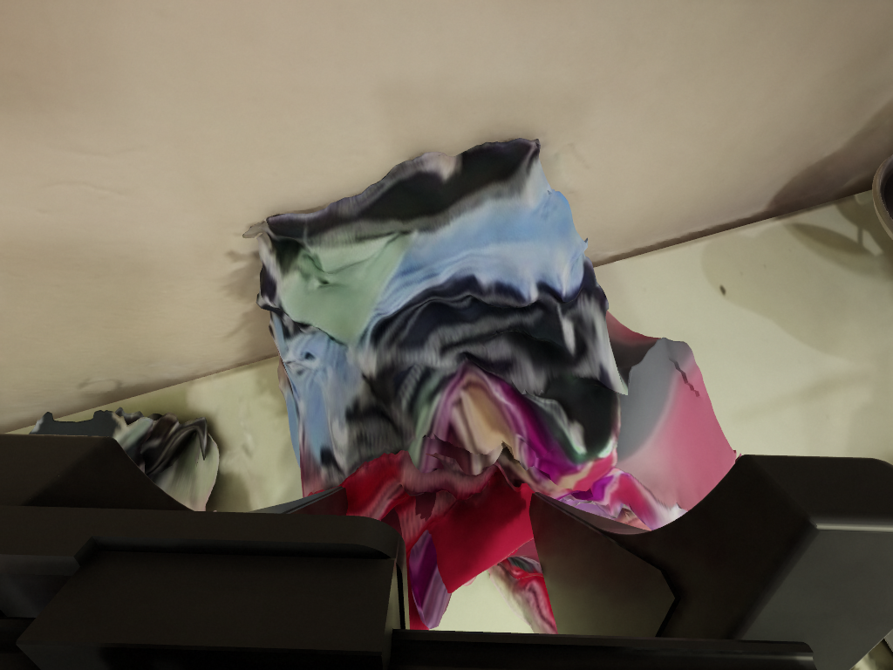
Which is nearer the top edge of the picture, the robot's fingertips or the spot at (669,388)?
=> The spot at (669,388) is nearer the top of the picture than the robot's fingertips.
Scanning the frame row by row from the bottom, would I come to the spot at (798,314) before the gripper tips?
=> No.
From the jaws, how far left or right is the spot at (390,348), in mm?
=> 25 mm left, more or less.
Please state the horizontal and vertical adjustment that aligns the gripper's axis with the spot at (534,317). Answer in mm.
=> Shift 42 mm right and 55 mm up.
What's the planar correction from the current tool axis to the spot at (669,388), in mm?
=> Move 105 mm right and 26 mm up.
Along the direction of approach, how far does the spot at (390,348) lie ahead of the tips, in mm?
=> 53 mm ahead.
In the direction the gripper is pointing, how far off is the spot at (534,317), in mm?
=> 54 mm along the approach axis.
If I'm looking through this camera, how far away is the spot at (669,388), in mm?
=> It's roughly 175 mm from the lens.
